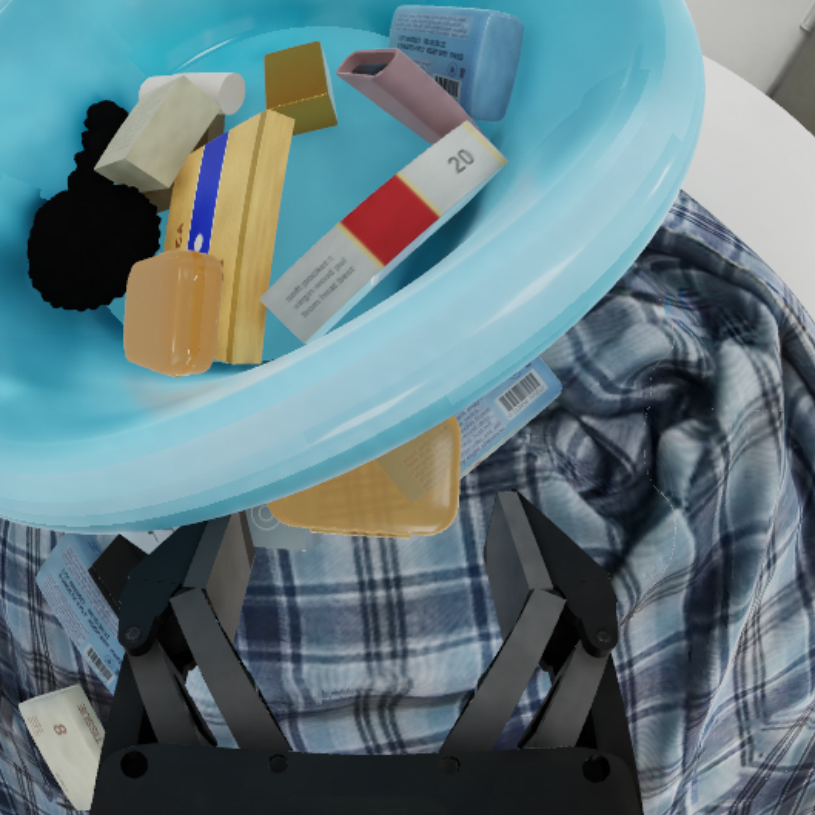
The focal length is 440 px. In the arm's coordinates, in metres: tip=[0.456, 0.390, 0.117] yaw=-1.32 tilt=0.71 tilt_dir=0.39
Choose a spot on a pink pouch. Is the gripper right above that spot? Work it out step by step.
Pink pouch: at (375, 67)
Where the gripper would land: (374, 507)
Gap right in the picture: about 0.006 m
Gap up in the picture: about 0.156 m
Picture right, in the arm's axes = (cos(yaw), sin(yaw)) = (cos(-1.32), sin(-1.32)) = (0.248, -0.969)
Picture up, in the arm's axes = (-sin(yaw), cos(yaw)) = (0.969, 0.248)
Move = gap right * picture right + gap up * picture up = 0.006 * (0.248, -0.969) + 0.156 * (0.969, 0.248) = (0.153, 0.033) m
New position = tip + move = (0.456, 0.390) + (0.153, 0.033) = (0.609, 0.423) m
Length of the move = sqrt(0.153^2 + 0.033^2) = 0.157 m
Lined up (within 0.02 m)? 0.157 >= 0.02, so no
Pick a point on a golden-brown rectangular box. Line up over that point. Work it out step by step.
Golden-brown rectangular box: at (311, 93)
Where the gripper would land: (374, 507)
Gap right in the picture: about -0.025 m
Gap up in the picture: about 0.179 m
Picture right, in the arm's axes = (cos(yaw), sin(yaw)) = (cos(-1.32), sin(-1.32)) = (0.248, -0.969)
Picture up, in the arm's axes = (-sin(yaw), cos(yaw)) = (0.969, 0.248)
Move = gap right * picture right + gap up * picture up = -0.025 * (0.248, -0.969) + 0.179 * (0.969, 0.248) = (0.167, 0.069) m
New position = tip + move = (0.456, 0.390) + (0.167, 0.069) = (0.623, 0.459) m
Length of the move = sqrt(0.167^2 + 0.069^2) = 0.181 m
Lined up already (within 0.02 m)? 0.181 >= 0.02, so no
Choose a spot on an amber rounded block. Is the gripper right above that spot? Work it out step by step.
Amber rounded block: at (174, 308)
Where the gripper would land: (374, 507)
Gap right in the picture: about -0.056 m
Gap up in the picture: about 0.059 m
Picture right, in the arm's axes = (cos(yaw), sin(yaw)) = (cos(-1.32), sin(-1.32)) = (0.248, -0.969)
Picture up, in the arm's axes = (-sin(yaw), cos(yaw)) = (0.969, 0.248)
Move = gap right * picture right + gap up * picture up = -0.056 * (0.248, -0.969) + 0.059 * (0.969, 0.248) = (0.043, 0.069) m
New position = tip + move = (0.456, 0.390) + (0.043, 0.069) = (0.499, 0.459) m
Length of the move = sqrt(0.043^2 + 0.069^2) = 0.081 m
Lined up (within 0.02 m)? 0.081 >= 0.02, so no
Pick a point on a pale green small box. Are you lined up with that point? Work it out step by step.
Pale green small box: at (153, 160)
Where the gripper would land: (374, 507)
Gap right in the picture: about -0.087 m
Gap up in the picture: about 0.135 m
Picture right, in the arm's axes = (cos(yaw), sin(yaw)) = (cos(-1.32), sin(-1.32)) = (0.248, -0.969)
Picture up, in the arm's axes = (-sin(yaw), cos(yaw)) = (0.969, 0.248)
Move = gap right * picture right + gap up * picture up = -0.087 * (0.248, -0.969) + 0.135 * (0.969, 0.248) = (0.109, 0.118) m
New position = tip + move = (0.456, 0.390) + (0.109, 0.118) = (0.565, 0.508) m
Length of the move = sqrt(0.109^2 + 0.118^2) = 0.161 m
Lined up (within 0.02 m)? 0.161 >= 0.02, so no
